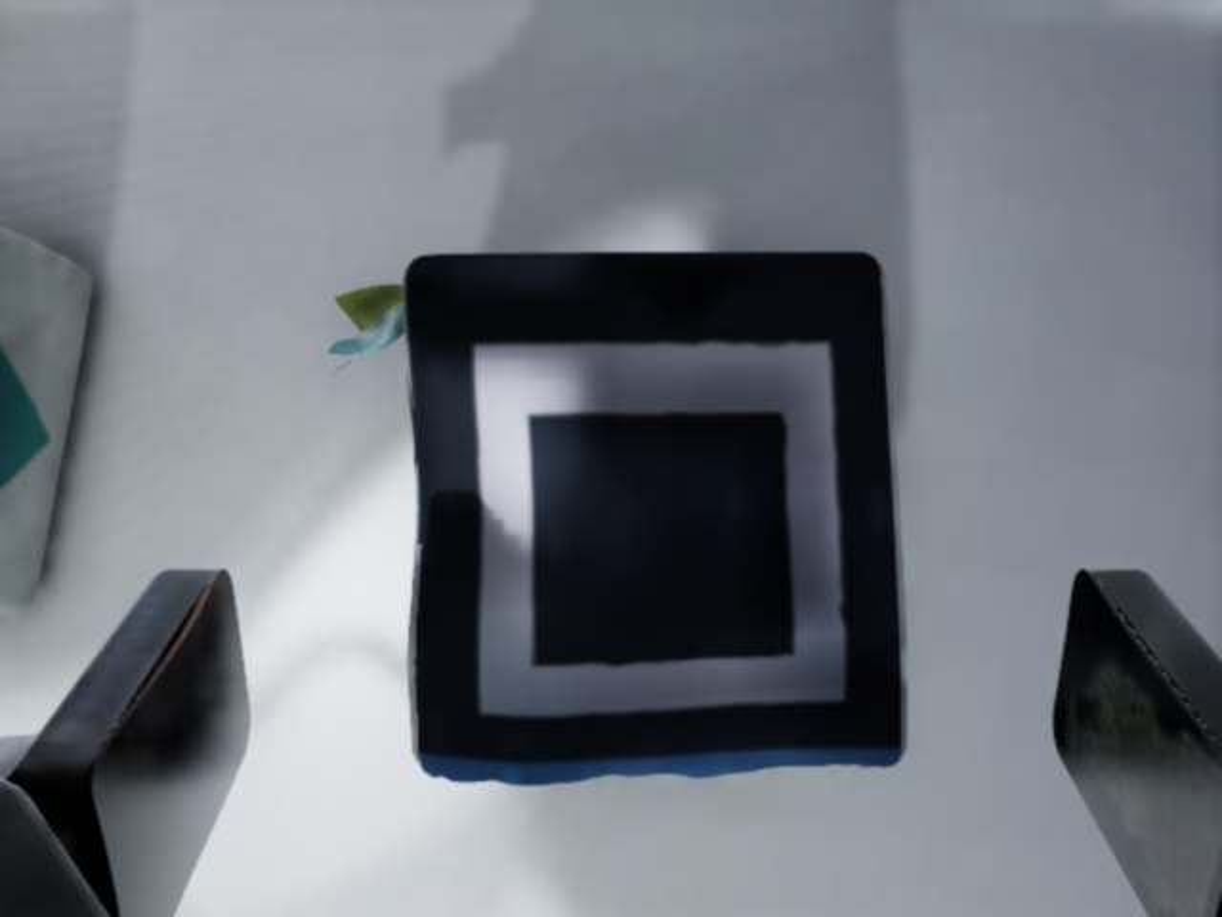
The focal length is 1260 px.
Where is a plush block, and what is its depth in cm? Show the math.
Pixel: (718, 602)
Endpoints: (606, 252), (631, 777)
Span in pixels = √((631 - 606)² + (777 - 252)²) = 526 px
True span ≈ 7.9 cm
Distance = focal length × true span / span in pixels = 1260 × 7.9 / 526 = 18.9 cm
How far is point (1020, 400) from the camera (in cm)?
26.9
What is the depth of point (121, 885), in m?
0.10
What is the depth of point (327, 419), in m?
0.27
